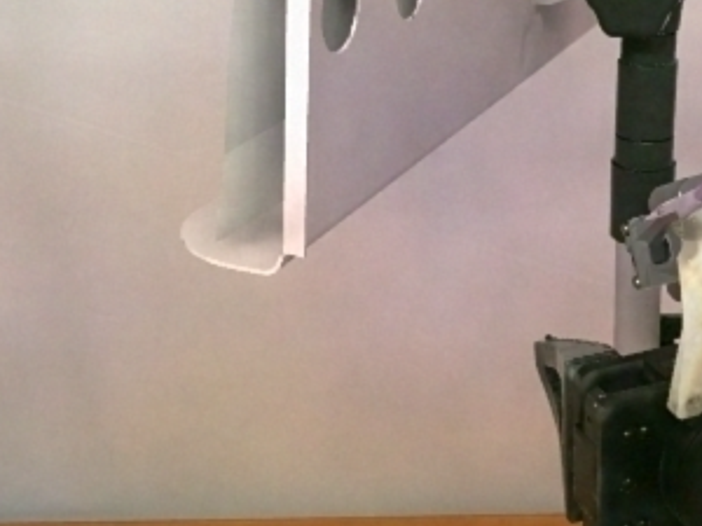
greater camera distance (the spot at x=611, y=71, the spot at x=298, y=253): spot at x=611, y=71
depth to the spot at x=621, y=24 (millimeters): 389
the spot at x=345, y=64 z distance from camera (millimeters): 277
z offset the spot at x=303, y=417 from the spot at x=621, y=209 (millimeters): 532
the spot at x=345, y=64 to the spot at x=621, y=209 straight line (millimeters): 193
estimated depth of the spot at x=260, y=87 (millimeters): 271
